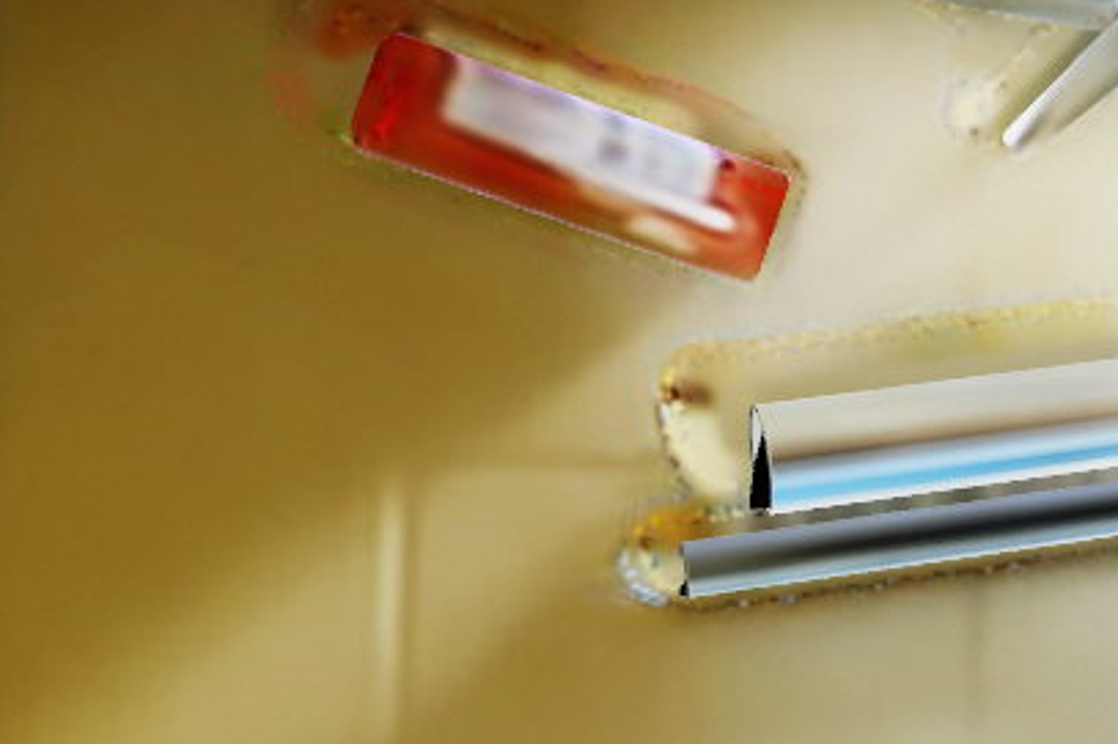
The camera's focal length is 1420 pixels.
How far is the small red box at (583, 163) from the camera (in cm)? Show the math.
True size ~ 7.8 cm
Endpoints: (363, 86), (774, 230)
Size in the image = sqrt((774 - 363)**2 + (230 - 86)**2) = 435 px
Distance = focal length * true size / size in the image = 1420 * 7.8 / 435 = 25.5 cm
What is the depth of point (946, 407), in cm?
25.2
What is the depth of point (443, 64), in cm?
25.6
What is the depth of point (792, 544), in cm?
25.8
